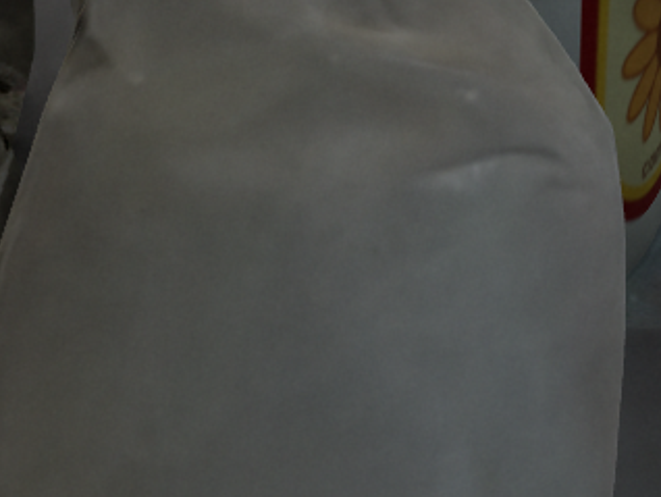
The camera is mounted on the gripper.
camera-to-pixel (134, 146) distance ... 29.1 centimeters
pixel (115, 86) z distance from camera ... 29.6 centimeters
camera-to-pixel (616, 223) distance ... 31.5 centimeters
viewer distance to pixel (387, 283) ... 27.9 centimeters
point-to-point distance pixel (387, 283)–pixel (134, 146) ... 5.3 centimeters
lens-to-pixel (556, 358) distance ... 29.9 centimeters
